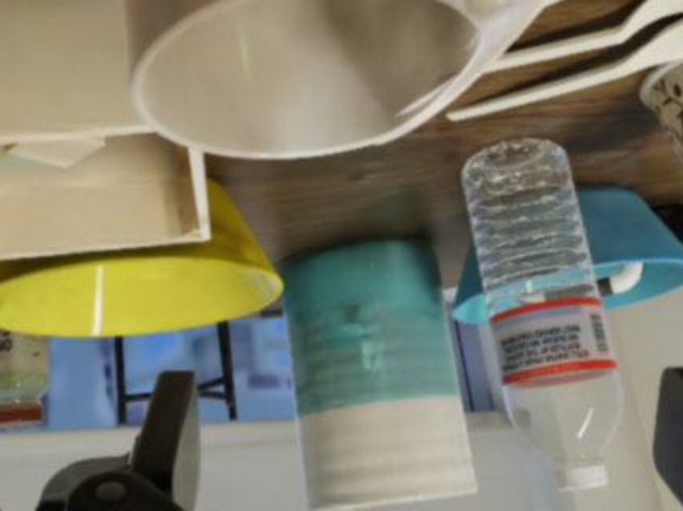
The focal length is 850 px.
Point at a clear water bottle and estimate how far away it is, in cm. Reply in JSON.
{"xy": [527, 223], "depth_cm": 47.8}
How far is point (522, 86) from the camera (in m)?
0.436
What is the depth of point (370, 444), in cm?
60.2
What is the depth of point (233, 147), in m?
0.216
